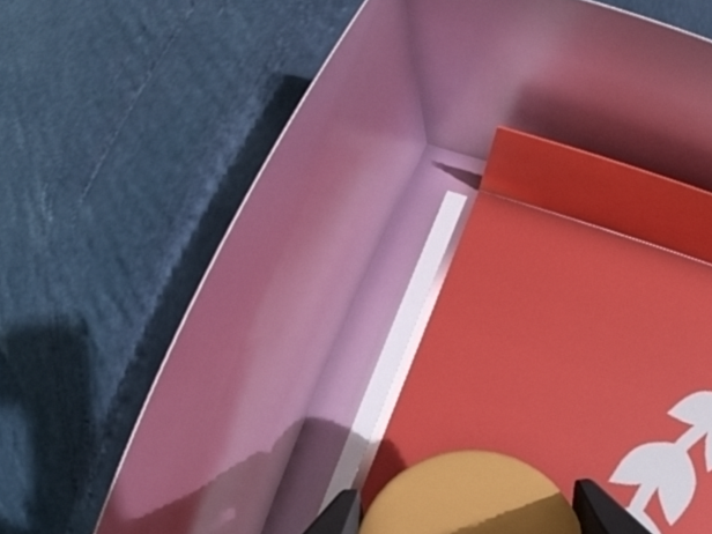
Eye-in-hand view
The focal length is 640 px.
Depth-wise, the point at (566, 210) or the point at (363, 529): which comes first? the point at (363, 529)
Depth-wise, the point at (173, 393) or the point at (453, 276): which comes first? the point at (173, 393)
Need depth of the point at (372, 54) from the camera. approximately 6 inches
